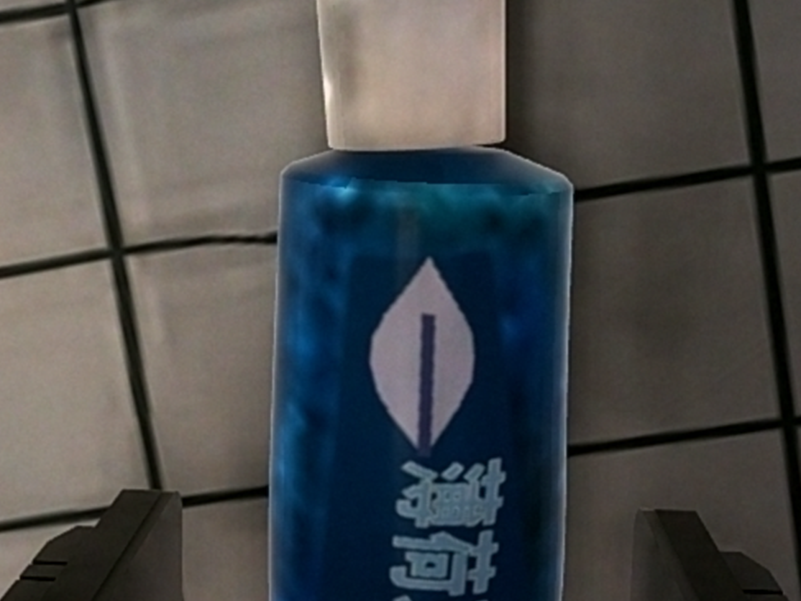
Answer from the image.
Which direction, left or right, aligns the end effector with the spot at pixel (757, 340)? right
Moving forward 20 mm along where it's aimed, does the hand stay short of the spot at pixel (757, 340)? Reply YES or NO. YES.
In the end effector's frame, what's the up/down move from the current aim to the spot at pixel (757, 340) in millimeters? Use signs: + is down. -23
